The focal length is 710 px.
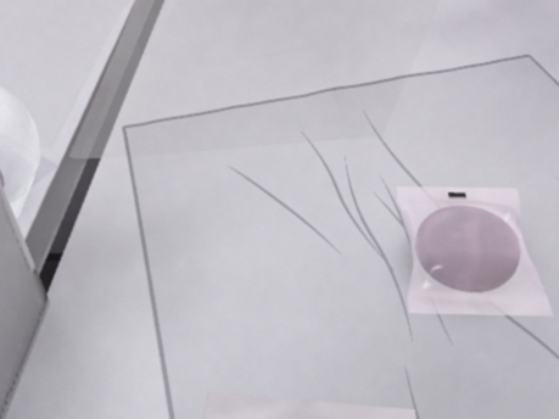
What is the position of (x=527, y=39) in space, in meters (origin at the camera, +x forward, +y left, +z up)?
(0.477, -0.168, 0.115)

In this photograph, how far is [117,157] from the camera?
392 mm

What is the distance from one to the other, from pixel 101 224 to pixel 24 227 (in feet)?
0.12

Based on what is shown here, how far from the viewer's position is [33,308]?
300 millimetres

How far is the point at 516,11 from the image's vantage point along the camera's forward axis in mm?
506

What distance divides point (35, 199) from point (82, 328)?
3.30 inches

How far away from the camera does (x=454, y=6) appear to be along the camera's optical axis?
51.3 cm

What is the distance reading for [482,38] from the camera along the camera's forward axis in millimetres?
480

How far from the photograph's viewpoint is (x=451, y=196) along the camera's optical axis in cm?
34.2

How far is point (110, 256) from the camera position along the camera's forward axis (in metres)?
0.34

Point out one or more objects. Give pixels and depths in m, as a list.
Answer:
- mauve packaged disc [487,257]: 0.299 m

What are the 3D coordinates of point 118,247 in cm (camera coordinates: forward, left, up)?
(34.2, 7.6, -1.8)

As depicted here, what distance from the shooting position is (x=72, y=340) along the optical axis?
30.2 centimetres
